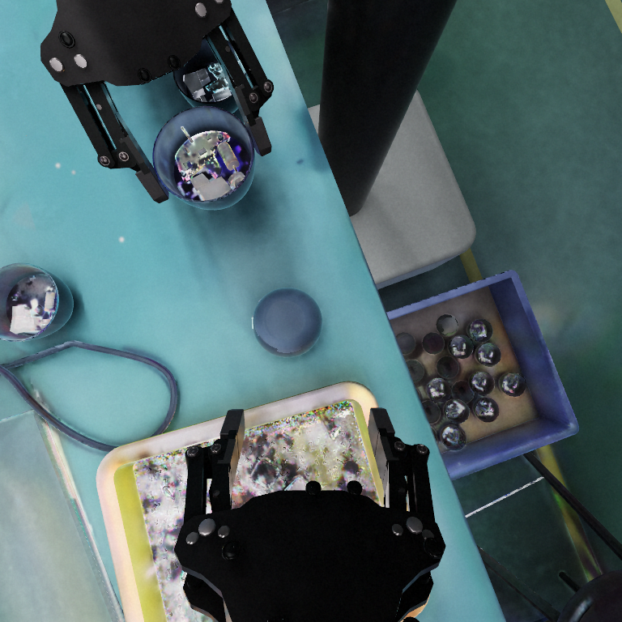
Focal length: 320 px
For this image, is the yellow parts tray seen at column 112, row 495 less than 20 inches away from the camera? (Y/N)
=> Y
is the surface at column 413, row 50 nearer to camera compared to the dark blue round container seen at column 191, row 141
(Y/N)
=> N
Need depth of the surface at column 207, row 531 from the camera. Write numbers in words.
=> Four inches
Can you tell how far the surface at column 391, row 203 is from the camera? Write numbers in words.
=> Thirty-one inches
